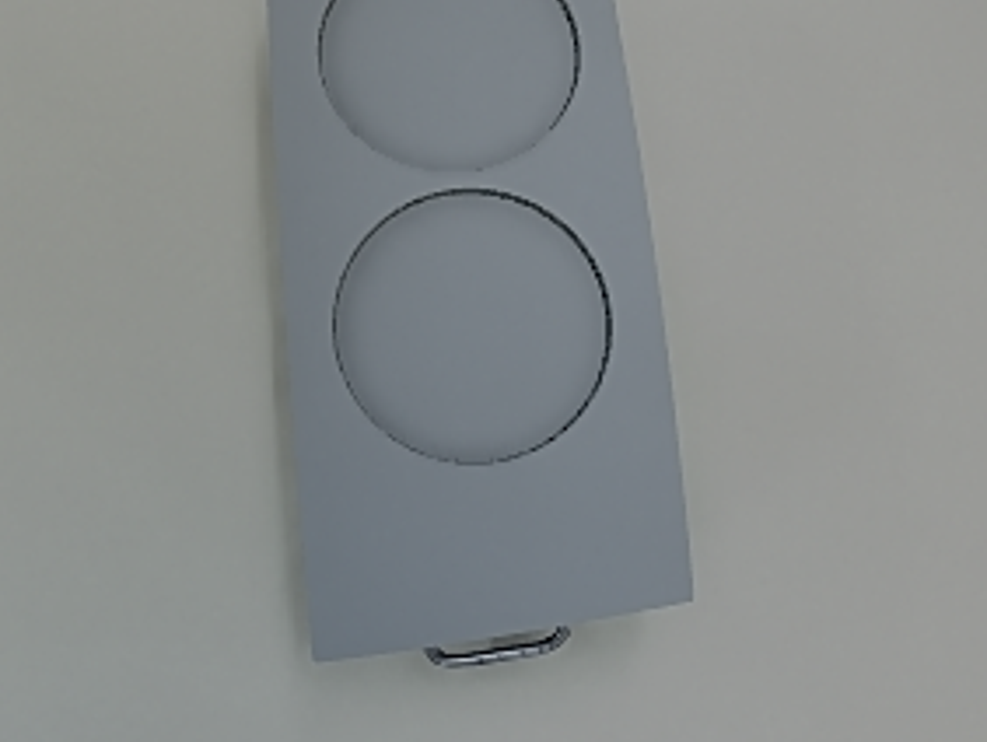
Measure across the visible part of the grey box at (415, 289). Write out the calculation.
Real size ≈ 12.1 cm
Edge pixels: (283, 302), (657, 268)
Size in pixels = √((657 - 283)² + (302 - 268)²) = 376 px
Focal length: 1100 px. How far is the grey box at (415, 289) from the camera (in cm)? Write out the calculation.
Depth = focal length × real size / size in pixels = 1100 × 12.1 / 376 = 35.4 cm
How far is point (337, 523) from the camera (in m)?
0.335
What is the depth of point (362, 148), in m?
0.356
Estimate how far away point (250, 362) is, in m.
0.411
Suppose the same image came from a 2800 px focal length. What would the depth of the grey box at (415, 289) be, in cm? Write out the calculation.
Depth = focal length × real size / size in pixels = 2800 × 12.1 / 376 = 90.1 cm
